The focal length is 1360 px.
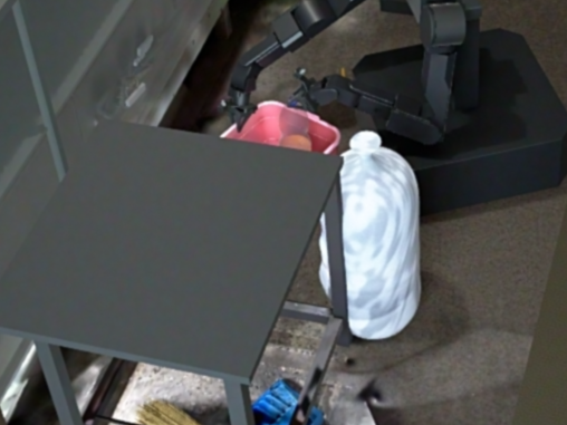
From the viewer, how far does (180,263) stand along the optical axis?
3296 millimetres

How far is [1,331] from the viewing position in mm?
3214

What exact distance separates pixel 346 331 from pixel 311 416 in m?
0.281

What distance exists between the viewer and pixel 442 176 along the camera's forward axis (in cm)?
424.6

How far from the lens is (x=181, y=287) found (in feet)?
10.633

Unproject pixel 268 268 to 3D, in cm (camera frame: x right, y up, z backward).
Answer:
(-3.6, -13.4, -326.1)

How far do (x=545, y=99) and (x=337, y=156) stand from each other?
1.140 metres

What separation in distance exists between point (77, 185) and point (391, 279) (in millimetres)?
939

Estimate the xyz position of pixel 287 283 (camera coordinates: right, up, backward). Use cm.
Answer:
(0.9, -16.9, -322.0)

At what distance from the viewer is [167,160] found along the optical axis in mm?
3566

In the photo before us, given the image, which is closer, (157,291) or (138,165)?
(157,291)

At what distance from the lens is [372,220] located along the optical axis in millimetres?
3683

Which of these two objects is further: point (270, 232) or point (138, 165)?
point (138, 165)

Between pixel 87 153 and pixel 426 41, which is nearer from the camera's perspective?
pixel 87 153

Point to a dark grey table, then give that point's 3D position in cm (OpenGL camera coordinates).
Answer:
[192, 281], at (-21.7, -16.5, -325.1)

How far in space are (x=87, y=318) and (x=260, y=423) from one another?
852 mm

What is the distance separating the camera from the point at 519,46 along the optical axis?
459.1 cm

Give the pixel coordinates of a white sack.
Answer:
[392,257]

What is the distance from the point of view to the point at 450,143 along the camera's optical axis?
14.026 ft
